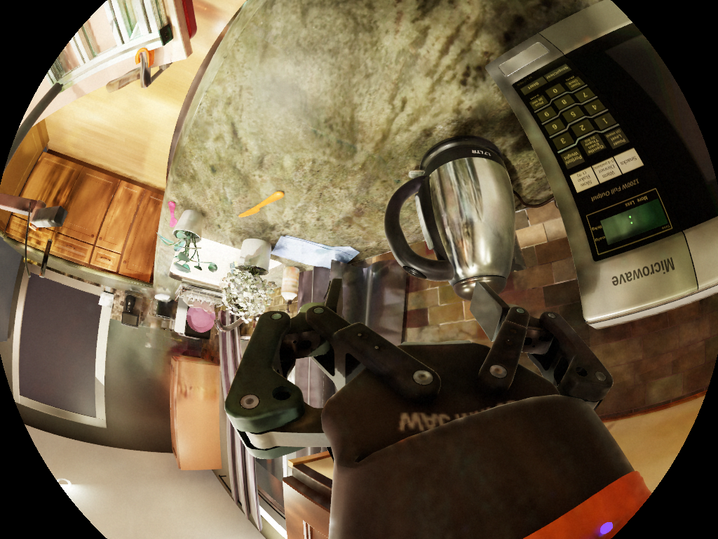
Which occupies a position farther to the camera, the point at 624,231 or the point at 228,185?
the point at 228,185

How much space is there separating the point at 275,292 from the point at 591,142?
130.4 cm

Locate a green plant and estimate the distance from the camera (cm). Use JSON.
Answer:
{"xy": [193, 227], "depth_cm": 53.1}

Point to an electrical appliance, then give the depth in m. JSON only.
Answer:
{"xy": [438, 147], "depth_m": 0.361}

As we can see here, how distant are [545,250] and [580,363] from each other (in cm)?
52.0

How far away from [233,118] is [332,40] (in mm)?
192

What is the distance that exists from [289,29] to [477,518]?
14.16 inches

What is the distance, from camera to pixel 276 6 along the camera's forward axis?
6.17 inches

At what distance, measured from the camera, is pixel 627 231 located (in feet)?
0.313

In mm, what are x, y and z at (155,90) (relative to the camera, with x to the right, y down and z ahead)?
(-1174, -1028, 864)

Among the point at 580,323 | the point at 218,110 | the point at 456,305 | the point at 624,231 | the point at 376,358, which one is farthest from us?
the point at 456,305

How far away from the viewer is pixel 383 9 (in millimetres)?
167

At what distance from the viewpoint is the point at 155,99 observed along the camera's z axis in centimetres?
91.7

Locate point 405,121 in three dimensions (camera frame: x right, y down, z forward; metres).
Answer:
(0.069, -0.218, 0.329)

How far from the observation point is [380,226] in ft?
2.106

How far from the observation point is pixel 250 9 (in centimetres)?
15.4

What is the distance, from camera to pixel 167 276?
113.6 cm

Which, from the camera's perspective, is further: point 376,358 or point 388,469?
point 376,358

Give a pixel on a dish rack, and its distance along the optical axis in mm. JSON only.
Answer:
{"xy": [199, 295], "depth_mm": 1352}

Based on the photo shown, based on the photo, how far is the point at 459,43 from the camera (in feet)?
0.643
